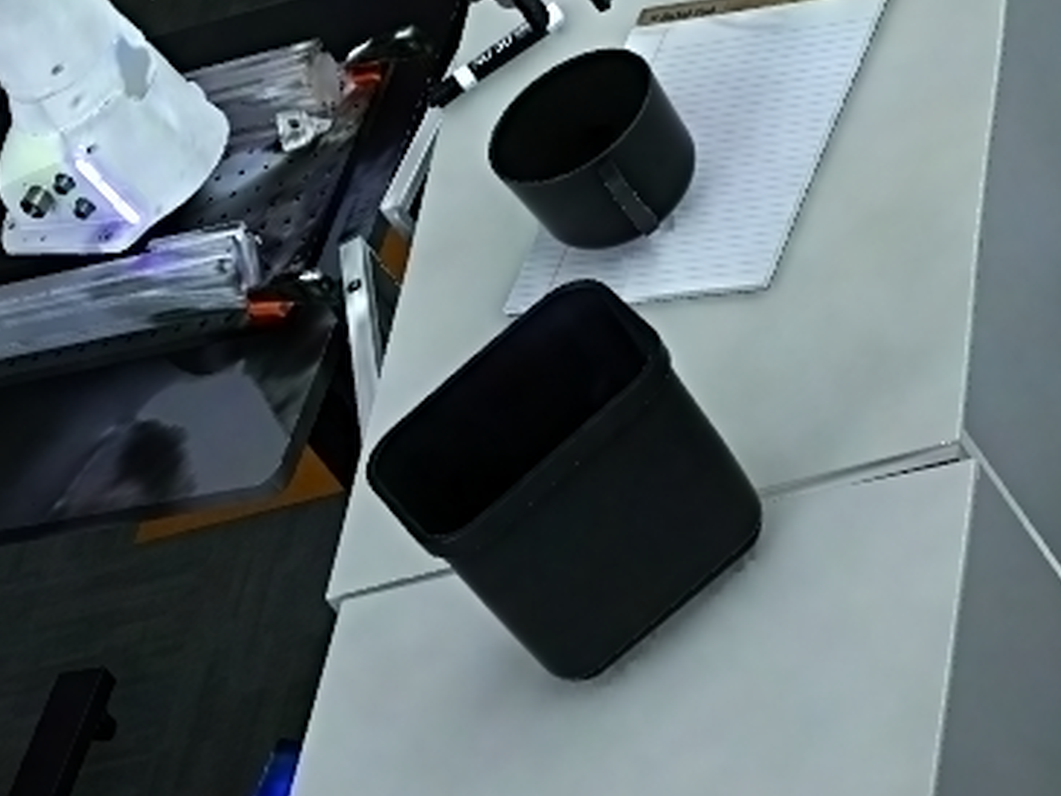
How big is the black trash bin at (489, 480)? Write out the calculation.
True size ~ 19.7 cm
Edges: (470, 360), (682, 606)
Size in pixels = sqrt((682 - 470)**2 + (606 - 360)**2) = 325 px
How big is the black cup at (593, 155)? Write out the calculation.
True size ~ 12.0 cm
Edges: (523, 203), (671, 104)
Size in pixels = sqrt((671 - 523)**2 + (203 - 104)**2) = 178 px
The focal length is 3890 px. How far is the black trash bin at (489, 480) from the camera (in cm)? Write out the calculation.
Depth = focal length * true size / size in pixels = 3890 * 19.7 / 325 = 235.8 cm
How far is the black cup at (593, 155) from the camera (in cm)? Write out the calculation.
Depth = focal length * true size / size in pixels = 3890 * 12.0 / 178 = 262.2 cm
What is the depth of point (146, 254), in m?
3.17
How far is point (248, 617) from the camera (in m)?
4.41
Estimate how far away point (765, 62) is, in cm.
273.0
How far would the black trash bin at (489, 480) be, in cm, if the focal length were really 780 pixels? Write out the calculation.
Depth = focal length * true size / size in pixels = 780 * 19.7 / 325 = 47.3 cm
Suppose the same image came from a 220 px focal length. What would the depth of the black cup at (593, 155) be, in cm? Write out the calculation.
Depth = focal length * true size / size in pixels = 220 * 12.0 / 178 = 14.8 cm
